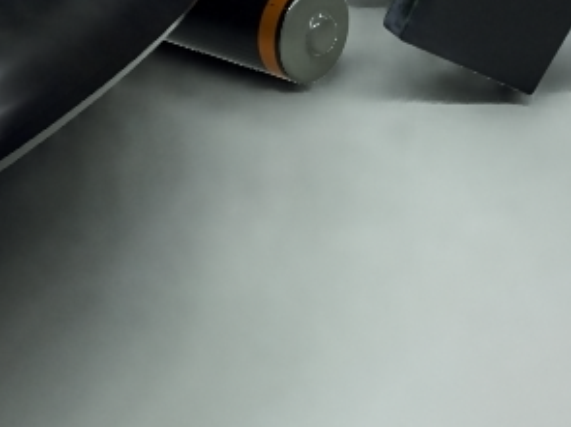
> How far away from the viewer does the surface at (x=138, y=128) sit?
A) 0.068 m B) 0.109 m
B) 0.109 m
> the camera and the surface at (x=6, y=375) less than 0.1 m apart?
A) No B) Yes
B) Yes
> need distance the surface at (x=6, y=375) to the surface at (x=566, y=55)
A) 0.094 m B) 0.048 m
A) 0.094 m
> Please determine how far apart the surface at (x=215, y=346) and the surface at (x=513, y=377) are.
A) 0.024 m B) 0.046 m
A) 0.024 m
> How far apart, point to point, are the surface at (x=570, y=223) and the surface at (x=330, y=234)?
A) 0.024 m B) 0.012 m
A) 0.024 m
